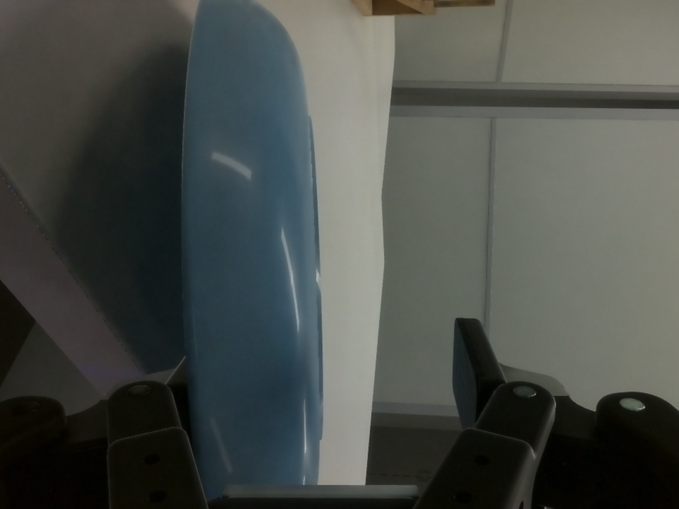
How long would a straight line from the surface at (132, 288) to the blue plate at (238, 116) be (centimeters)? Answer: Approximately 8.3 centimeters.
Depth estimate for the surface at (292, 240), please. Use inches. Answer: 5.3 inches.
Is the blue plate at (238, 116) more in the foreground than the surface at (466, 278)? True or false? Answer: true
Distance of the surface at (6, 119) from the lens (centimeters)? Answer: Depth: 13.2 centimeters.
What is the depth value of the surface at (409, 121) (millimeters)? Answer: About 1804 millimeters from the camera.
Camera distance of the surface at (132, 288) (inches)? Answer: Estimated at 7.4 inches.
